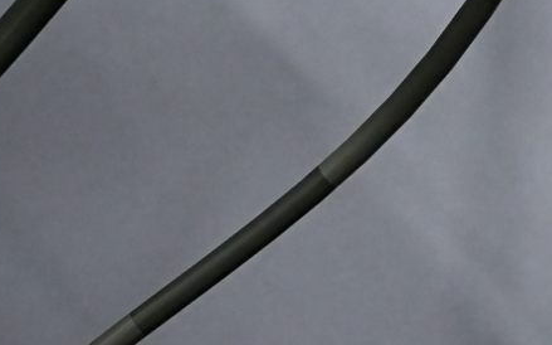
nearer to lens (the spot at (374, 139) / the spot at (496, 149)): The spot at (374, 139)
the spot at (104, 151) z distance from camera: 4.1 feet
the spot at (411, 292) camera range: 4.1 feet
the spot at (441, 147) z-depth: 3.9 feet
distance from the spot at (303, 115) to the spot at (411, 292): 0.3 feet
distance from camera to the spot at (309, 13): 3.8 feet
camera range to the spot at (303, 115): 4.0 feet
